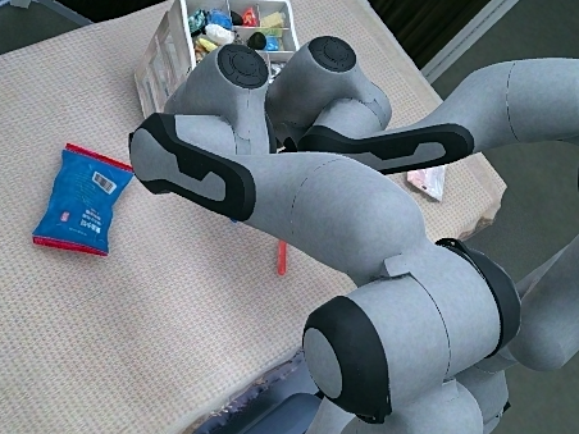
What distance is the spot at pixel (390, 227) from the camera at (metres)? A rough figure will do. 0.8 m.
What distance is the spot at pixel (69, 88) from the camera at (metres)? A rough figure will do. 1.5 m.
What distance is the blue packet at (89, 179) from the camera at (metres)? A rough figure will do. 1.4 m.
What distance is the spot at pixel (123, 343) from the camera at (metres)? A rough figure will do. 1.4 m.
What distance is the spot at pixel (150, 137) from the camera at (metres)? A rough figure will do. 1.0 m.
